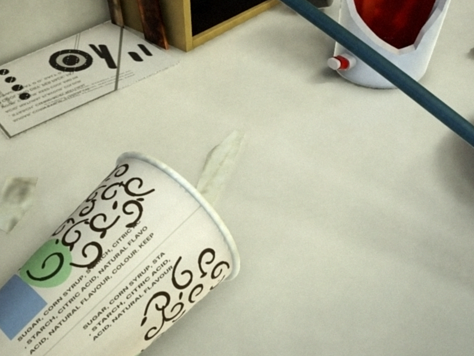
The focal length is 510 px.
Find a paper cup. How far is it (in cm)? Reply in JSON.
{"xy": [53, 305], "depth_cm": 21.1}
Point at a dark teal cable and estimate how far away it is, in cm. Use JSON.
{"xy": [352, 42], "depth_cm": 27.1}
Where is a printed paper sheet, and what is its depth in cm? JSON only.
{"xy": [81, 78], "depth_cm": 47.5}
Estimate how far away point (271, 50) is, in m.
0.496
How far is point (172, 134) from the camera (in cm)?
40.2
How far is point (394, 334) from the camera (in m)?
0.259
